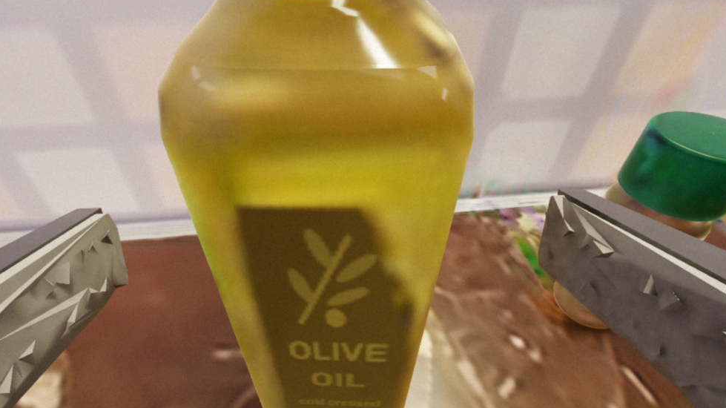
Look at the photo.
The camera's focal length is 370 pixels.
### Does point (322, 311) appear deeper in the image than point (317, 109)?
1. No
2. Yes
2. Yes

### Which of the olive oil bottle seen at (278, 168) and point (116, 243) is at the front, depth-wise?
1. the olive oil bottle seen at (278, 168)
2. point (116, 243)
1. the olive oil bottle seen at (278, 168)

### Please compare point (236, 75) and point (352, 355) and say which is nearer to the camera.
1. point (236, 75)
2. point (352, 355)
1. point (236, 75)

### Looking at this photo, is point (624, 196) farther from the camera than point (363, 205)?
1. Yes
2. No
1. Yes

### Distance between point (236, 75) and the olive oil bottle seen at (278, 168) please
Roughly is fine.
1 cm

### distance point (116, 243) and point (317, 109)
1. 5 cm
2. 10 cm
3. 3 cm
1. 5 cm

